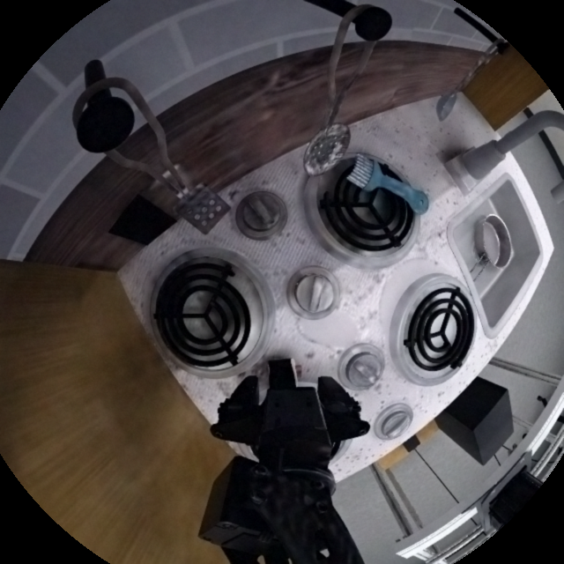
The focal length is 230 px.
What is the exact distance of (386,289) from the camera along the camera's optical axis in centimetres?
22.3

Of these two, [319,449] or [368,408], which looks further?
[368,408]

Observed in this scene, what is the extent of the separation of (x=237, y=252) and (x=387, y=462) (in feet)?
3.19

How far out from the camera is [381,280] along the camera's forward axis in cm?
22.3

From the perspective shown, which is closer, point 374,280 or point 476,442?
point 374,280

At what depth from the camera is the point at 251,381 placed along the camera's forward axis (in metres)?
0.17

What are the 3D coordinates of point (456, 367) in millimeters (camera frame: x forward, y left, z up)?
(201, -206, -102)

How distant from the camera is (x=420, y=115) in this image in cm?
23.2

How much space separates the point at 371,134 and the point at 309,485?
12.98 inches

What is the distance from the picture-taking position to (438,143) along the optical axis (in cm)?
23.1

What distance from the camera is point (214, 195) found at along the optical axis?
147 millimetres

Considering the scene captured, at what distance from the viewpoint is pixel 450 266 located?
224 mm

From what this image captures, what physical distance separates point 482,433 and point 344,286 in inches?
25.59

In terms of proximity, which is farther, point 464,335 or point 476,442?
point 476,442

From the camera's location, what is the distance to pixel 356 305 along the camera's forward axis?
22.3 cm

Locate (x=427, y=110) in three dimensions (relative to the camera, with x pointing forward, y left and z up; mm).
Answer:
(233, -230, 270)

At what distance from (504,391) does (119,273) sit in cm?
88.0
